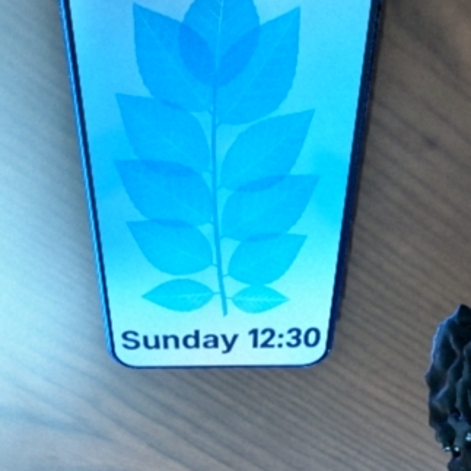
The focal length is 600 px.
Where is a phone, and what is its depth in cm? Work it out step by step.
Position in the image: (212, 213)
Endpoints: (77, 131), (363, 131)
Size in the image = 363 - 77 = 286 px
Real size ≈ 7.6 cm
Depth = focal length × real size / size in the image = 600 × 7.6 / 286 = 15.9 cm
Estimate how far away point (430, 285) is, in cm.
19.9
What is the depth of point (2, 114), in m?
0.17
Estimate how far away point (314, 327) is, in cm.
19.8
